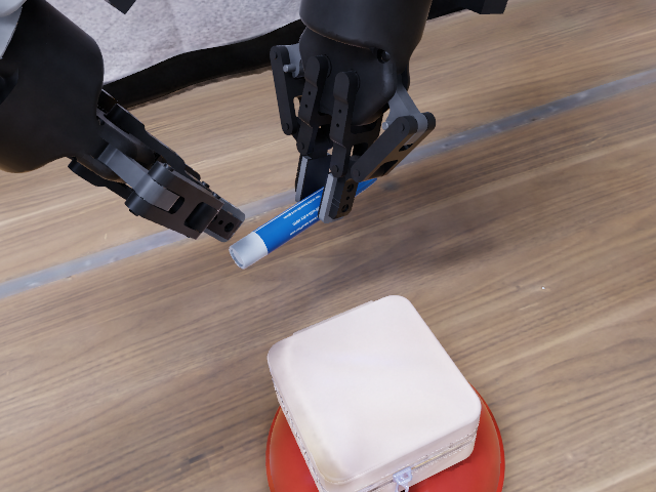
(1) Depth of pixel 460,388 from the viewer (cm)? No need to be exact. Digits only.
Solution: 35
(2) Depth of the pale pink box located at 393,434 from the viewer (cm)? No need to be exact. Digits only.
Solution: 33
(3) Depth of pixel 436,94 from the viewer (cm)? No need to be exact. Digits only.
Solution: 73
